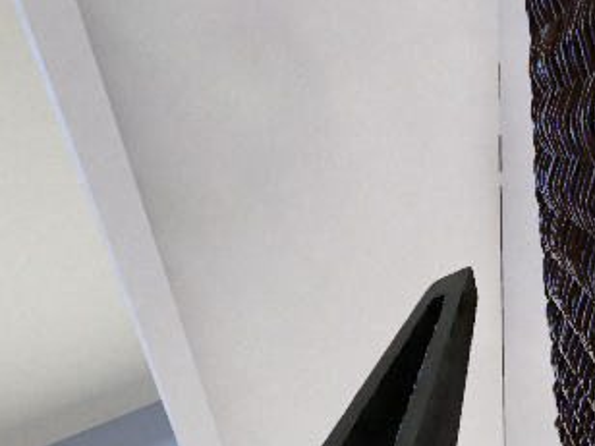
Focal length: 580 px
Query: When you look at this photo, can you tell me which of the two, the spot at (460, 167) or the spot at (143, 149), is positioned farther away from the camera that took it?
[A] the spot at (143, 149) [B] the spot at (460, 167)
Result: [B] the spot at (460, 167)
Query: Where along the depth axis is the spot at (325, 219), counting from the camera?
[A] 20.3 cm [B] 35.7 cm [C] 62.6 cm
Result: [C] 62.6 cm
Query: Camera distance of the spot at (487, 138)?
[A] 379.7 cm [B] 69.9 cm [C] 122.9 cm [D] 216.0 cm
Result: [B] 69.9 cm
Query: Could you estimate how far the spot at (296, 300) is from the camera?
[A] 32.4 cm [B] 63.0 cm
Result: [B] 63.0 cm
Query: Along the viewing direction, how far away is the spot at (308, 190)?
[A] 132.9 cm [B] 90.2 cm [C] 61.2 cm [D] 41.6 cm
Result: [C] 61.2 cm
